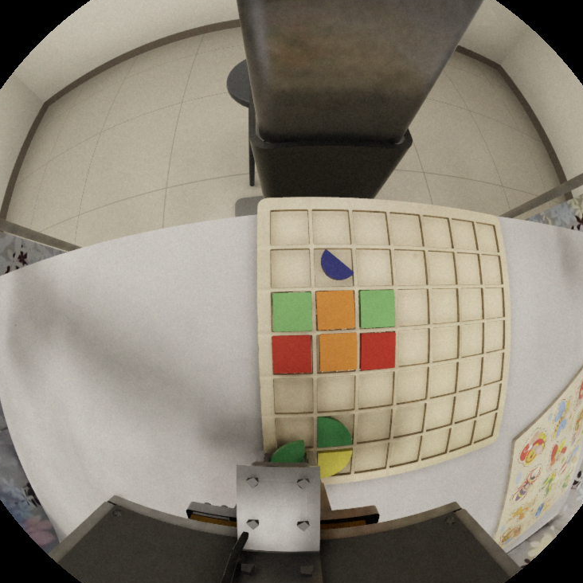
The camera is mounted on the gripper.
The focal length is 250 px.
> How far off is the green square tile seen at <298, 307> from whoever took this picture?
Seen from the camera, the green square tile seen at <298, 307> lies at a depth of 0.162 m.
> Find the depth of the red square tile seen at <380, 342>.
The distance from the camera to the red square tile seen at <380, 342> comes out to 0.159 m.
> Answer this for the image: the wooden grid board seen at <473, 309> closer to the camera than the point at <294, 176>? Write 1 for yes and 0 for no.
1
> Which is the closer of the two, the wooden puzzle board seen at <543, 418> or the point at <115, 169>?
In the depth comparison of the wooden puzzle board seen at <543, 418> and the point at <115, 169>, the closer one is the wooden puzzle board seen at <543, 418>.
